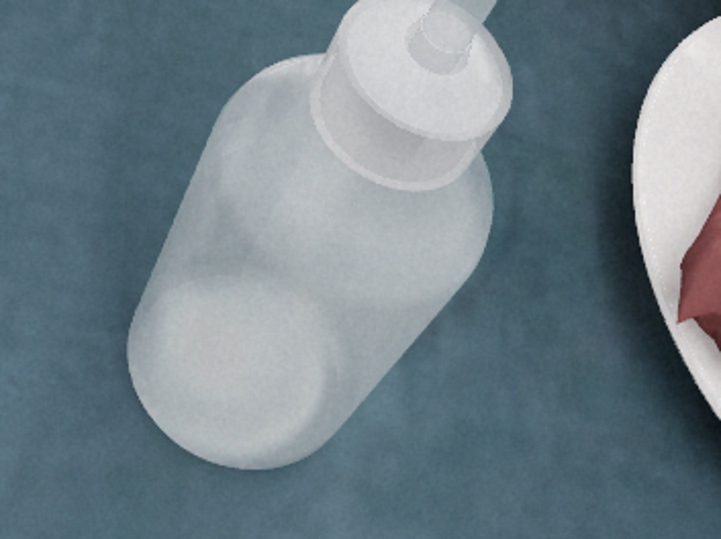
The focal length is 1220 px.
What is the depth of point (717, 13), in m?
0.384
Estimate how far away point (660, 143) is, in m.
0.321
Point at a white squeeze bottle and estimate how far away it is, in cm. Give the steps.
Pixel: (237, 348)
Edges: (224, 105), (487, 168)
Size in pixels = √((487 − 224)² + (168 − 105)²) = 270 px
Actual size ≈ 4.4 cm
Distance from the camera = focal length × actual size ÷ size in pixels = 1220 × 4.4 ÷ 270 = 19.9 cm
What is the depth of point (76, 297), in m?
0.263
